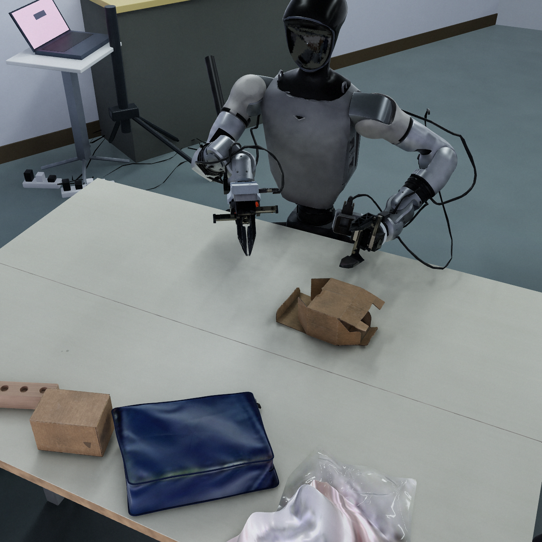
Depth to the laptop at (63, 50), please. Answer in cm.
I'd say 275.5 cm.
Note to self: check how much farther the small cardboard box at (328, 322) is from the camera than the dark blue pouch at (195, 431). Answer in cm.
About 20.2 cm.
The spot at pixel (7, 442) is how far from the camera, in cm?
100.7 cm, roughly.
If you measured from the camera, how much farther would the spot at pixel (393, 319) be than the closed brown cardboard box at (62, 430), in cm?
By about 29.2 cm.
